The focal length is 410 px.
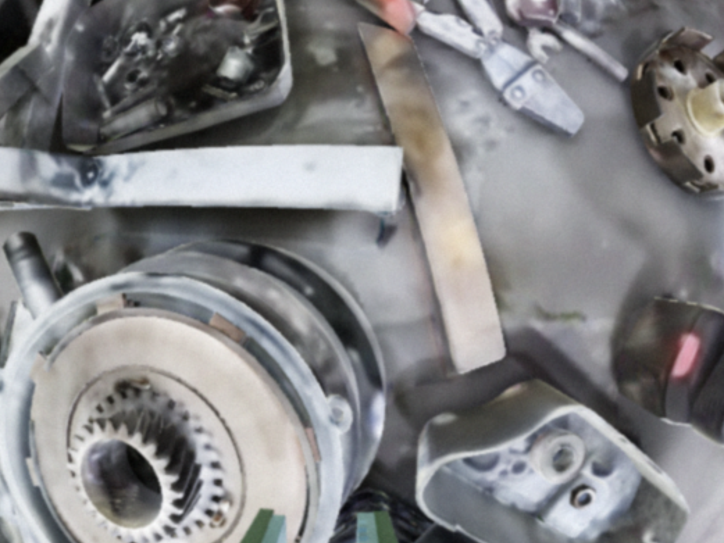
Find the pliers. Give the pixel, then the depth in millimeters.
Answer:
(500, 72), 225 millimeters

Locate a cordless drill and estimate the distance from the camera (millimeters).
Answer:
(666,367), 182 millimeters

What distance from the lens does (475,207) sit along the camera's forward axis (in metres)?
0.241

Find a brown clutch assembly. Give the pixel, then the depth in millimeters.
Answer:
(705, 113), 196 millimeters

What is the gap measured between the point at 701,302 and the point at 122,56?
47.3 centimetres

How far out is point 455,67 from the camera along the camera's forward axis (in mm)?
242

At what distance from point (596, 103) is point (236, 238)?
261 millimetres

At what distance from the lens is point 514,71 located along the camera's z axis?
225mm

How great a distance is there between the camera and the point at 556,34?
0.762 ft

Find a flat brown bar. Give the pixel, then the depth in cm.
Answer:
(407,81), 23.0 cm

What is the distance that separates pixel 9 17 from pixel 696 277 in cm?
59.0

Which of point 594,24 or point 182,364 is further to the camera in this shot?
point 594,24

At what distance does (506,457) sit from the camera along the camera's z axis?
0.234 m

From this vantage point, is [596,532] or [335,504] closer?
[335,504]

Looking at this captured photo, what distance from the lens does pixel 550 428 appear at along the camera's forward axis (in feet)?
0.761

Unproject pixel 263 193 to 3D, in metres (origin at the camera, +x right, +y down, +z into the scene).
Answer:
(-0.048, -0.038, 0.193)

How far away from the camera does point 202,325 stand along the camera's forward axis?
0.125 meters

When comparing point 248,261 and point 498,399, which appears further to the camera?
point 498,399

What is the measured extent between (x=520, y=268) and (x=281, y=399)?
174 millimetres

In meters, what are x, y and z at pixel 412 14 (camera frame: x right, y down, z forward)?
(0.032, -0.159, 0.218)

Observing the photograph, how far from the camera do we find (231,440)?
0.123 metres
